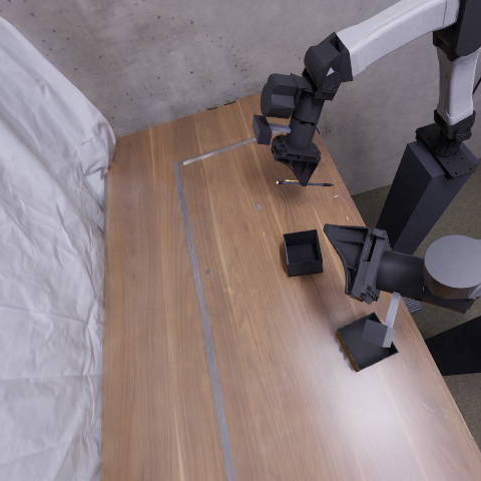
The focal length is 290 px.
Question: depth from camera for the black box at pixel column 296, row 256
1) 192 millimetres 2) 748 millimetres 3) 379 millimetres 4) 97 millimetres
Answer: 2

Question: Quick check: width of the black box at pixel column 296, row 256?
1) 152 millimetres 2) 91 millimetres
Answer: 2

